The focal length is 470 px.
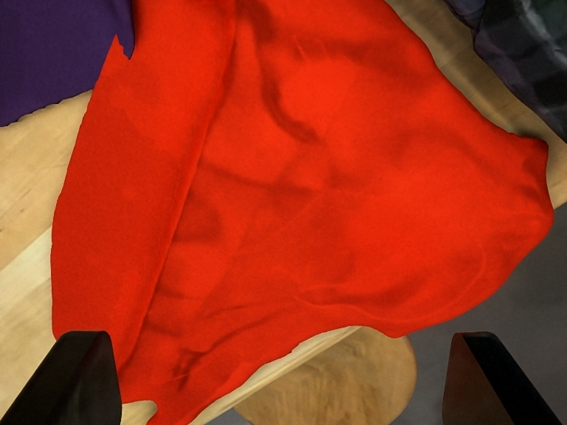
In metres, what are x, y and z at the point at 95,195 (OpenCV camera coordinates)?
(-0.125, -0.012, 0.310)

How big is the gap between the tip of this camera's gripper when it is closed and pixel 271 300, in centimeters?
23.1

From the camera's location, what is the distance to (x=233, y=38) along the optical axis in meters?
0.250

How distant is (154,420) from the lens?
371mm

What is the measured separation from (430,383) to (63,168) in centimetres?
162.3

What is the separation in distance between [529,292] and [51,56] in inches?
61.10

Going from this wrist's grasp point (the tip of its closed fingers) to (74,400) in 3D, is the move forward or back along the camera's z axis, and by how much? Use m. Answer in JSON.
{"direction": "back", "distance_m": 0.022}

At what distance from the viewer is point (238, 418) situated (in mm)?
1765

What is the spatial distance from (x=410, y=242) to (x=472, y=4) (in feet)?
0.464

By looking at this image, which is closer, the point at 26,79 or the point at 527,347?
the point at 26,79

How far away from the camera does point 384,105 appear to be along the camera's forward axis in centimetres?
25.6

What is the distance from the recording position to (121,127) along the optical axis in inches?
11.48

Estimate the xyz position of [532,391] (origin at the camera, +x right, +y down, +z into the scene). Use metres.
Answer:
(0.036, 0.026, 0.066)

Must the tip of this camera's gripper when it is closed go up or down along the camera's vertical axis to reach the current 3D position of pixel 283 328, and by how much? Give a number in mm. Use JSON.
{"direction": "down", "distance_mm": 56}

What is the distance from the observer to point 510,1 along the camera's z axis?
204mm

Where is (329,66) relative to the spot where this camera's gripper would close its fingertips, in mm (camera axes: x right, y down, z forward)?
(25, -105, 159)

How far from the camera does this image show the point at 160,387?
363mm

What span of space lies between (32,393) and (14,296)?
0.331 meters

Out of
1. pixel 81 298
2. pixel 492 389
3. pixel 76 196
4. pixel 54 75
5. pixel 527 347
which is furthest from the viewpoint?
pixel 527 347

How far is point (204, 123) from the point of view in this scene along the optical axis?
0.908ft

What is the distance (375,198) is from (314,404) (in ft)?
2.072

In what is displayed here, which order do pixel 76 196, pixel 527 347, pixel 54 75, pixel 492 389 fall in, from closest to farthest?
pixel 492 389
pixel 54 75
pixel 76 196
pixel 527 347

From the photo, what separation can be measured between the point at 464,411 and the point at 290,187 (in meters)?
0.200

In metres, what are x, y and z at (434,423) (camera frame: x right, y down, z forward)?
(0.559, 0.783, 1.723)

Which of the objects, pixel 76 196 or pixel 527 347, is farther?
pixel 527 347

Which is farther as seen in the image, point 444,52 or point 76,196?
point 76,196

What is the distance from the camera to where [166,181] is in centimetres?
30.4
